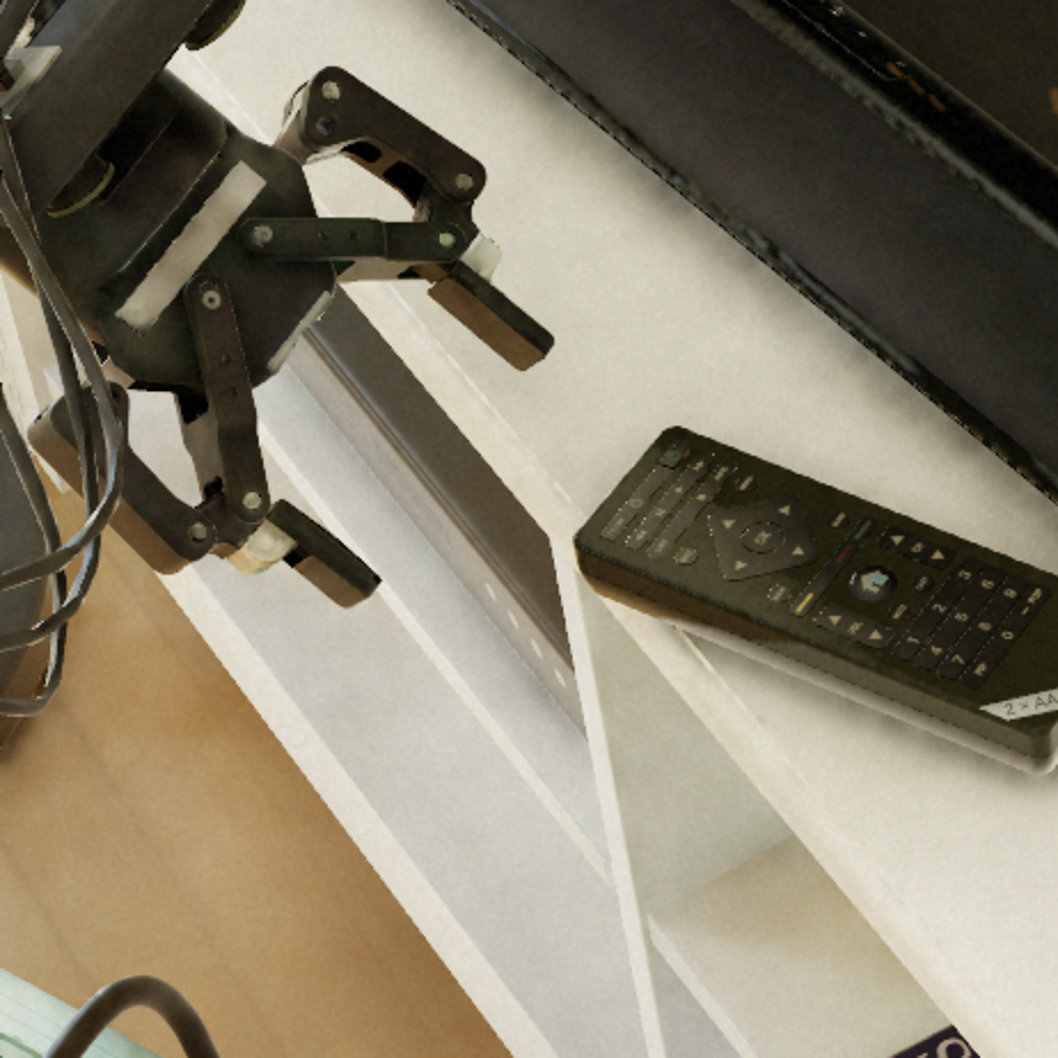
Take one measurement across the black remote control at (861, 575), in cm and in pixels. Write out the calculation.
Actual size ≈ 5.7 cm
Edge pixels: (817, 685), (888, 508)
Size in the image = √((888 - 817)² + (685 - 508)²) = 191 px
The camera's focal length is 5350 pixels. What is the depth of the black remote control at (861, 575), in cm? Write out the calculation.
Depth = focal length × actual size / size in the image = 5350 × 5.7 / 191 = 159.7 cm
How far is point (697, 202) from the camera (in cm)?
162.9
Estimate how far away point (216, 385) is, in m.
1.507
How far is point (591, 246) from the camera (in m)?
1.660
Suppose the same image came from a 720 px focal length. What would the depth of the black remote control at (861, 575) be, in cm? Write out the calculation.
Depth = focal length × actual size / size in the image = 720 × 5.7 / 191 = 21.5 cm
